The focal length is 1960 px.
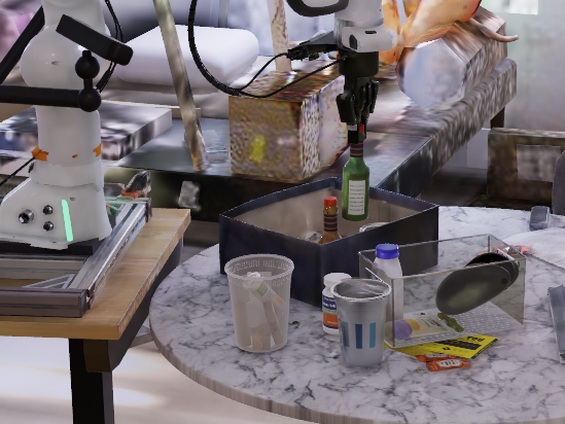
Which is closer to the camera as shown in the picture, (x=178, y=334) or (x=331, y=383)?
(x=331, y=383)

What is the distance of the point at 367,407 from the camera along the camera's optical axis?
120.18 inches

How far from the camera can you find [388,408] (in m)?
3.047

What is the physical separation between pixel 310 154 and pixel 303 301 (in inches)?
71.44

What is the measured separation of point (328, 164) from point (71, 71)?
2073mm

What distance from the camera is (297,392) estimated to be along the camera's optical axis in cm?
311.1

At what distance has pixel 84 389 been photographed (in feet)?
11.852

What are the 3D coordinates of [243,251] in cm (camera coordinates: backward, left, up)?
(-356.5, 7.1, -7.2)

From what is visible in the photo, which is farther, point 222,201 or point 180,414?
point 222,201

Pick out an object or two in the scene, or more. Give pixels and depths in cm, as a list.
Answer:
- green bottle (357, 204): 354.9 cm

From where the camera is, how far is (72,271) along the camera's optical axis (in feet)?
11.408

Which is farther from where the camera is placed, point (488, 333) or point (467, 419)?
point (488, 333)

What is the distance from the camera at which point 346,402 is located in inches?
120.83

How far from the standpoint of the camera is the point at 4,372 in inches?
201.69

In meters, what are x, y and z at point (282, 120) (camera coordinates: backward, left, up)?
(-5.206, 0.000, 0.242)

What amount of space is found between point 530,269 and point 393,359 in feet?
1.635

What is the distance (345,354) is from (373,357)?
46 millimetres

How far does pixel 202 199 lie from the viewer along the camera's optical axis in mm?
5335
